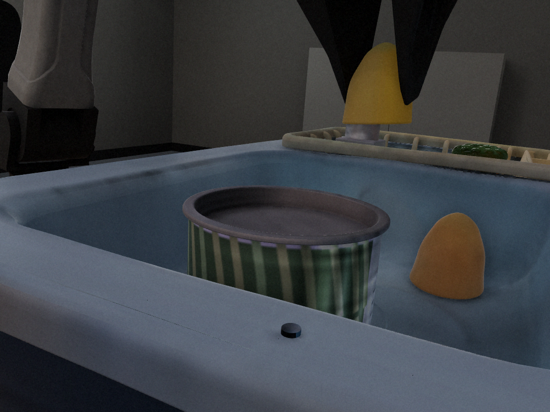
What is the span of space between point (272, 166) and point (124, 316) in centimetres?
22.9

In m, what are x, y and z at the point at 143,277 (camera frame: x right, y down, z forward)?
(-0.028, 0.015, 0.098)

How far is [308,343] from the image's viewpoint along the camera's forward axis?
7.7 cm

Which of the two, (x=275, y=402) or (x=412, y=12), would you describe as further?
(x=412, y=12)

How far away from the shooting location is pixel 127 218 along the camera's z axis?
197mm

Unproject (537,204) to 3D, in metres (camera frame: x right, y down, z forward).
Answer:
(0.139, -0.001, 0.247)

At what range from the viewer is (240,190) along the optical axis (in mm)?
174

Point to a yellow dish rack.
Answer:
(323, 140)

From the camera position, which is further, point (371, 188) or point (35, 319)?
point (371, 188)

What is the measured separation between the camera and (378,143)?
33.6cm

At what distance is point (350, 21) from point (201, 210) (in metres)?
0.146

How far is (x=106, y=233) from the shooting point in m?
0.187

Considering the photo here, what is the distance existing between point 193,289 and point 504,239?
0.218m

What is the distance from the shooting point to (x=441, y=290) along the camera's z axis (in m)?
0.231

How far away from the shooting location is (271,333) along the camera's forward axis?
0.260ft

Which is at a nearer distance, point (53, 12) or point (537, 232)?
point (537, 232)

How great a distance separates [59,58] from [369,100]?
1.012 feet

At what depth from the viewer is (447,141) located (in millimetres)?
386
